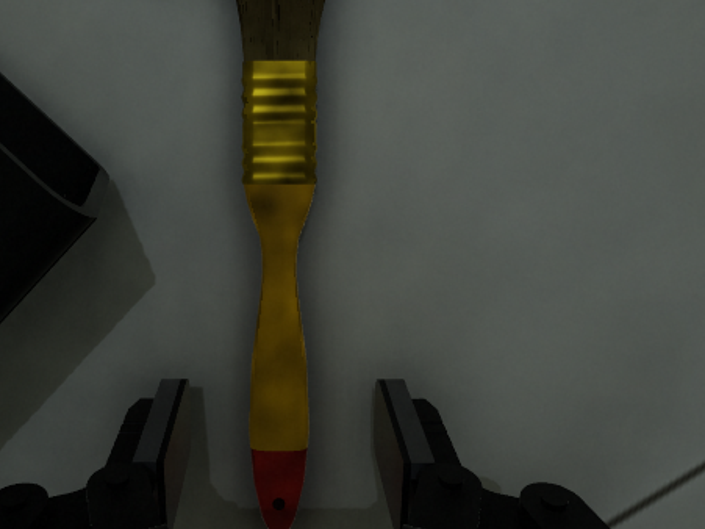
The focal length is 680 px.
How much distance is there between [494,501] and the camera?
144mm

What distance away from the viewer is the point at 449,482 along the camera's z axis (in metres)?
0.138

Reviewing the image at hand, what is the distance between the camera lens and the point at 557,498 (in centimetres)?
13.7

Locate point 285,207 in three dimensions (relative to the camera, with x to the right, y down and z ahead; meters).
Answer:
(-0.020, -0.016, 0.182)

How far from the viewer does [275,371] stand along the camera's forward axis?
189 millimetres

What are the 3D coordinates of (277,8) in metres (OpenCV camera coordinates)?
(-0.021, -0.069, 0.175)

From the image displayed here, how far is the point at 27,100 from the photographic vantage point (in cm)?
17.6

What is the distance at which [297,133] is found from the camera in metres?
0.179

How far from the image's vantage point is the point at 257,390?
190 millimetres

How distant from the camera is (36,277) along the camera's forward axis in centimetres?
13.5

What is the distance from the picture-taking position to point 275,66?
17.6cm
